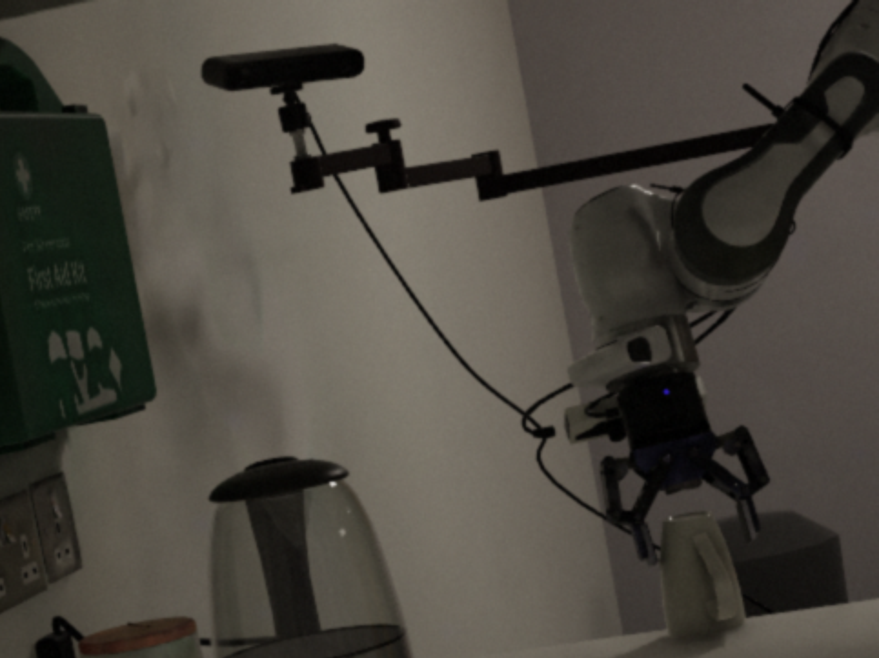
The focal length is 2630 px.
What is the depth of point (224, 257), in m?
2.886
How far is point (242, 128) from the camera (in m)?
3.048
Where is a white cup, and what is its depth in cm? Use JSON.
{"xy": [697, 584], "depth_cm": 232.4}
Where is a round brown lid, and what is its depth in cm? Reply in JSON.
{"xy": [171, 628], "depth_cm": 209.0}
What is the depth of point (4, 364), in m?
1.983
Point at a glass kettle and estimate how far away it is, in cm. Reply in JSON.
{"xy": [319, 631], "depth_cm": 201.6}
